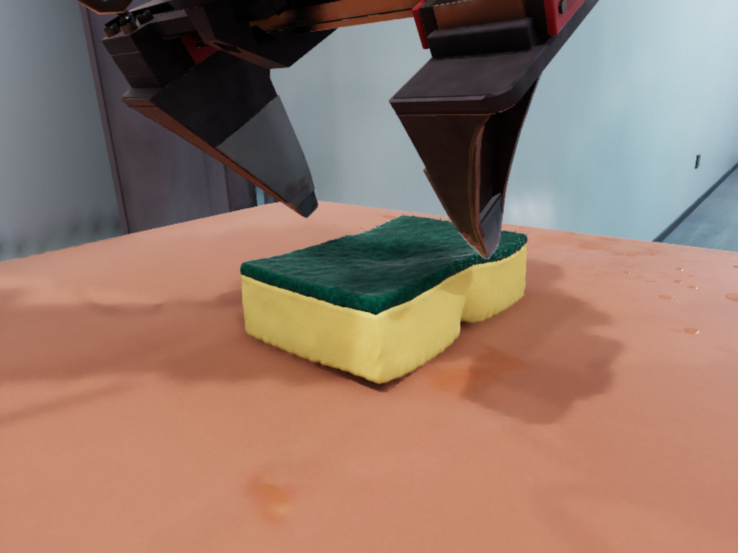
From the viewpoint of this photo, the point at (263, 429) is 15 centimeters away.
Comparing the point at (275, 429) and the point at (73, 274), the smaller distance from the camera belongs to the point at (275, 429).
The depth offset of the point at (337, 317) relative to the point at (452, 20) is 5 centimeters.
The estimated depth of the point at (159, 173) from the camera is 64 centimeters.
The point at (343, 485) appears at a camera distance of 12 centimeters.
The 3D distance between the point at (159, 173) and the point at (275, 429) comes to 57 centimeters.
